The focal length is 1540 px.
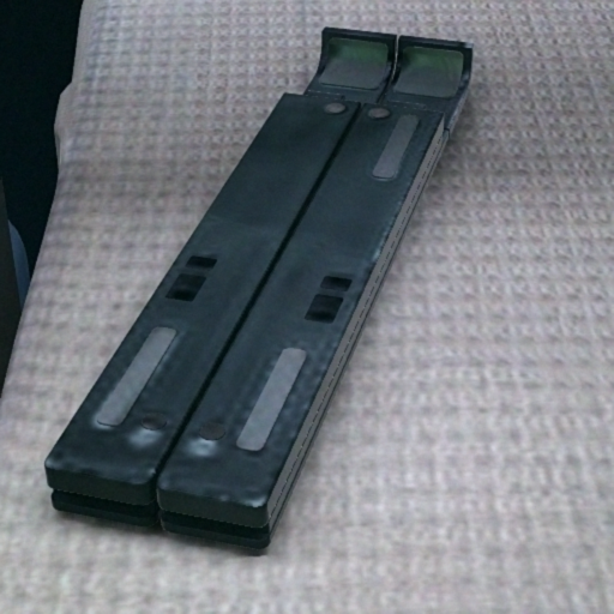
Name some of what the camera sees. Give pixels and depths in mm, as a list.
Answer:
- black folded laptop stand (216, 378): 421 mm

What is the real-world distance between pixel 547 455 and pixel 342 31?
23.8 cm

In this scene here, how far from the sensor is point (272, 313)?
446 millimetres

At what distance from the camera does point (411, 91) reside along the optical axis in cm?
58.6

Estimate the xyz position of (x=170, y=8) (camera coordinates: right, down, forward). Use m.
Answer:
(-0.059, -0.129, 0.665)

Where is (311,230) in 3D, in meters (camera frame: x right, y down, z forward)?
(0.001, -0.024, 0.483)

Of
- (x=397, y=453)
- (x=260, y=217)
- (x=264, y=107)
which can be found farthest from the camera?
(x=264, y=107)

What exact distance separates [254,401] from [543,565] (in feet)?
0.29

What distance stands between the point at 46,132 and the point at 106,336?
1.658 feet

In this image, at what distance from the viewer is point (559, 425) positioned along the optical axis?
432 mm

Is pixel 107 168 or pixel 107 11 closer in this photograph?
pixel 107 168

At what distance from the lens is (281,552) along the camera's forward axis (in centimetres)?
39.1

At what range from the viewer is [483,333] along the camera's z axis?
18.42 inches

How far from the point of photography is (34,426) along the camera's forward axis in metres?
0.43

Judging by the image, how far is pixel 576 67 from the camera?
615 mm

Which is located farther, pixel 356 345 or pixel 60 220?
pixel 60 220

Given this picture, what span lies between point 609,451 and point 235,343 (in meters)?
0.11

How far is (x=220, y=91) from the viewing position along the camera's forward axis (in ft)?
1.98
